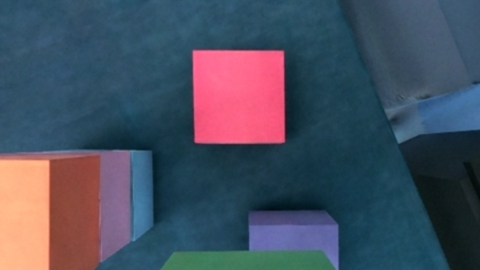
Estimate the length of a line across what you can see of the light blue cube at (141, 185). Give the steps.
Real size ≈ 7.1 cm
Edges: (141, 150), (141, 235)
Size in pixels = 235 − 150 = 85 px
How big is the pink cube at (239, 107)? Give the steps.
Real size ≈ 7.1 cm
Edges: (239, 50), (239, 143)
Size in pixels = 143 − 50 = 93 px
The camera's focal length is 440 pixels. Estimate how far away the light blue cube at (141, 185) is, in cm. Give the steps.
Depth = focal length × real size ÷ size in pixels = 440 × 7.1 ÷ 85 = 36.8 cm
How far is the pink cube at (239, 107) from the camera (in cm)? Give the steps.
Depth = focal length × real size ÷ size in pixels = 440 × 7.1 ÷ 93 = 33.6 cm
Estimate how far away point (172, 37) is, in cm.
40.9
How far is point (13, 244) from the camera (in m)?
0.208
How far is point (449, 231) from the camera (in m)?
0.499
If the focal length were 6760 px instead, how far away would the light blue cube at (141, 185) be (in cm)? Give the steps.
Depth = focal length × real size ÷ size in pixels = 6760 × 7.1 ÷ 85 = 564.7 cm
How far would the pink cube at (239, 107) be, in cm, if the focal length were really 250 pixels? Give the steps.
Depth = focal length × real size ÷ size in pixels = 250 × 7.1 ÷ 93 = 19.1 cm
